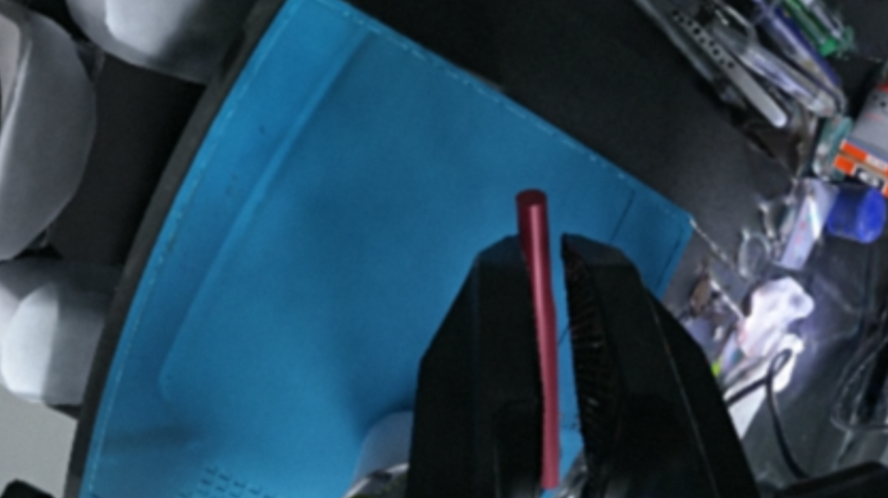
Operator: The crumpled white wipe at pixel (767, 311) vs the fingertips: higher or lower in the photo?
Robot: Lower
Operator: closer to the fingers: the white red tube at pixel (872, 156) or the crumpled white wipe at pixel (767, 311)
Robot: The crumpled white wipe
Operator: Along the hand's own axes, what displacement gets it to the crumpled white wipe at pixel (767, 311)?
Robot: Right 6.5 inches, down 5.8 inches and forward 5.3 inches
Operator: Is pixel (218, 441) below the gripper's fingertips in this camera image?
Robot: Yes
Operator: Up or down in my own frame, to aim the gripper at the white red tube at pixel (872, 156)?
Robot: Down
